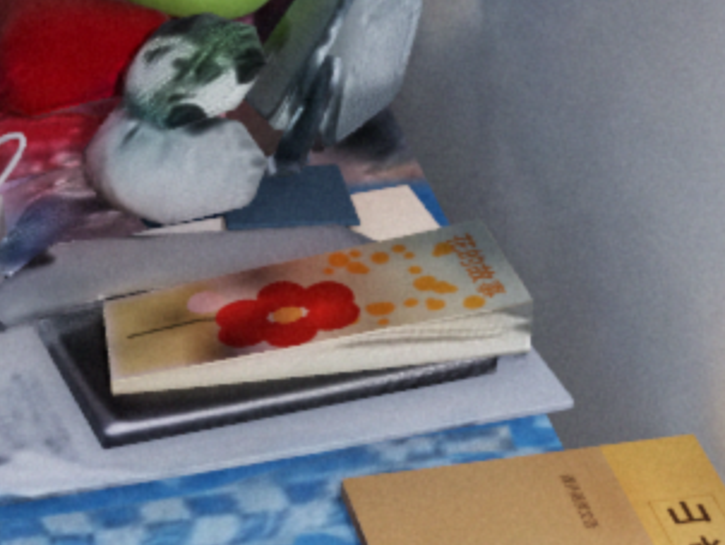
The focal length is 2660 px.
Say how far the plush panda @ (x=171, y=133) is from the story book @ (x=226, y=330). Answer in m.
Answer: 0.16 m
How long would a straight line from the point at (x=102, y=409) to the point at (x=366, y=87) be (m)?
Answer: 0.26 m
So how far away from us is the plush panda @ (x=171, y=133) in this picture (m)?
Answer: 1.39 m
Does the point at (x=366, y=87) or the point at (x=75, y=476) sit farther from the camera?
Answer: the point at (x=366, y=87)
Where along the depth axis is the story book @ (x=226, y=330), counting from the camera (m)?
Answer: 1.27 m
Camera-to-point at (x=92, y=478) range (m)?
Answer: 1.21 m
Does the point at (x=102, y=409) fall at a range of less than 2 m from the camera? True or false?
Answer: true
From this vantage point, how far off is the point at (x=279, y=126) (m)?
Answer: 1.38 m
